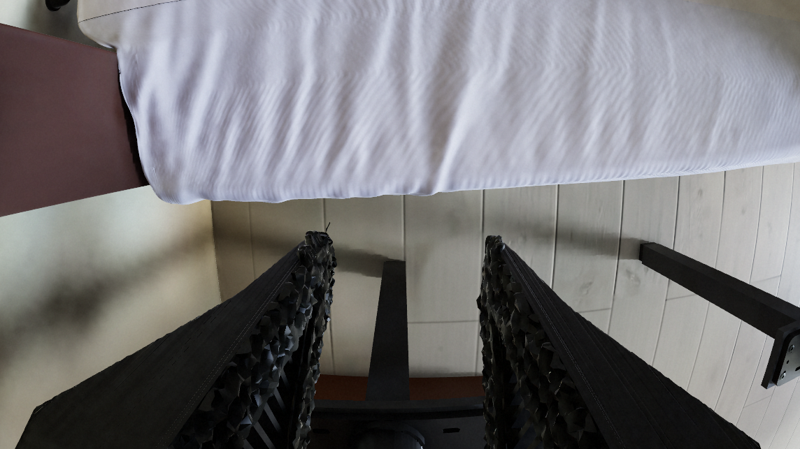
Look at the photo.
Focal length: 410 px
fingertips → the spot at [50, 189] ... 0.228 m
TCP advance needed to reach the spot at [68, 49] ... 0.126 m
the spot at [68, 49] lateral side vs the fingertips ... left
